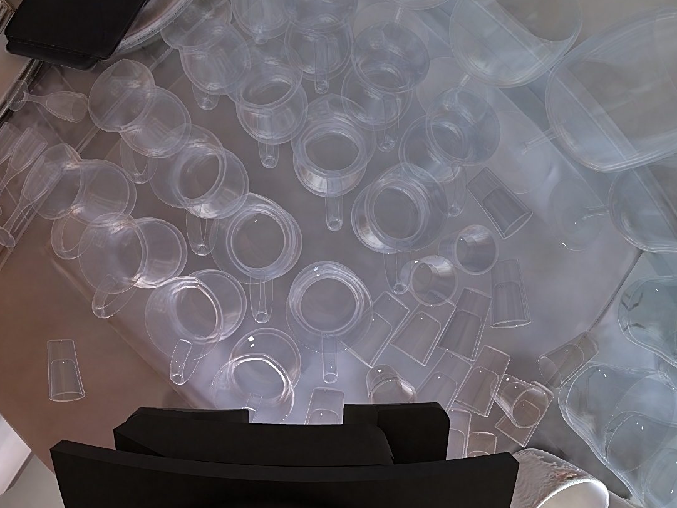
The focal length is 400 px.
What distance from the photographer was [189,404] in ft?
0.984

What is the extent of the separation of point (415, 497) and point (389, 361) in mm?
243

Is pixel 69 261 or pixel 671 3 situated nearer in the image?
pixel 671 3

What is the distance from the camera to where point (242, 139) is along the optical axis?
0.983 ft

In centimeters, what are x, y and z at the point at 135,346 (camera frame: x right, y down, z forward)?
(-16.6, 7.7, 29.7)

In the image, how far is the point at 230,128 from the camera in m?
0.299

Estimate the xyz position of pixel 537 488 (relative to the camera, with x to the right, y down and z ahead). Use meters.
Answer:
(0.152, 0.175, 0.243)

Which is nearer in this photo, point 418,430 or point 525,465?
point 418,430

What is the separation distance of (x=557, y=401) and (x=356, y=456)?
0.326 meters

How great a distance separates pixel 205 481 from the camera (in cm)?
6.8

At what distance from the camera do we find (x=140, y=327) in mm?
297

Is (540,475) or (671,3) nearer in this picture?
(671,3)

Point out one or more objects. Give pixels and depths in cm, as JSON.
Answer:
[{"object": "small stemmed glass", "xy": [24, 201], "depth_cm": 27.1}, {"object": "small clear glass", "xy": [507, 298], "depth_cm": 28.4}]

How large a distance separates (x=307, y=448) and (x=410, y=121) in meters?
0.275

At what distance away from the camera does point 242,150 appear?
0.300 metres

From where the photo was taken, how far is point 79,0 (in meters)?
0.252

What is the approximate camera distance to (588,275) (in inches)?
12.52

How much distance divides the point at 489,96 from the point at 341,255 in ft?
0.611
